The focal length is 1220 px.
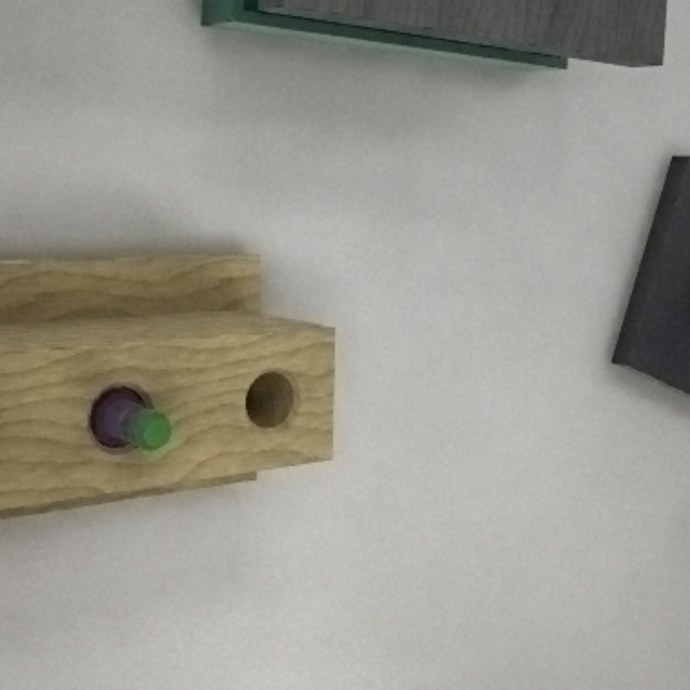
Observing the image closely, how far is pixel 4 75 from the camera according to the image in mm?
353

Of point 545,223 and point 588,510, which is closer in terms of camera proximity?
point 545,223

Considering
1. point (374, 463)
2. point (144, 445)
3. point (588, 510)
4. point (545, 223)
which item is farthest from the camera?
point (588, 510)

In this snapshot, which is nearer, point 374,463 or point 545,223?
point 374,463

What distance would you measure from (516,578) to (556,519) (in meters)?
0.031

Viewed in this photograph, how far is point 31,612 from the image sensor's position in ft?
1.255

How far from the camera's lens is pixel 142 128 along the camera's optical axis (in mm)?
382

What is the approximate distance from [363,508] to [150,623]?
9.1 centimetres

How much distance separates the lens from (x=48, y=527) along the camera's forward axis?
382 mm

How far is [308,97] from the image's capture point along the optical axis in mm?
418

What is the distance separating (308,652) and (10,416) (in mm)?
186

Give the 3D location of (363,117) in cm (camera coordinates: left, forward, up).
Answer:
(-0.7, 43.3, 8.2)

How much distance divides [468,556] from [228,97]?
20.9 centimetres

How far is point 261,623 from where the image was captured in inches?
17.14

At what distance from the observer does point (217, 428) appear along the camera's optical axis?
1.124 ft

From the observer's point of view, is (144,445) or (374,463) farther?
(374,463)

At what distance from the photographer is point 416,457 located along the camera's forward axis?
18.44 inches

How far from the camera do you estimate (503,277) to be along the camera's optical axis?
1.587ft

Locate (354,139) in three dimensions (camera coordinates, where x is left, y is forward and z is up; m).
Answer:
(-0.003, 0.432, 0.074)

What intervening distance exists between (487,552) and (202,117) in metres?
0.215

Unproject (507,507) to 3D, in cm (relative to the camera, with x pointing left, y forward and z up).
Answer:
(-6.6, 50.1, -6.5)

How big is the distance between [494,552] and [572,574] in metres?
0.049

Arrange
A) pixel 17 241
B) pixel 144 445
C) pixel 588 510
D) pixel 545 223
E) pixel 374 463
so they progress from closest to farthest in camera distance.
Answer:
pixel 144 445
pixel 17 241
pixel 374 463
pixel 545 223
pixel 588 510
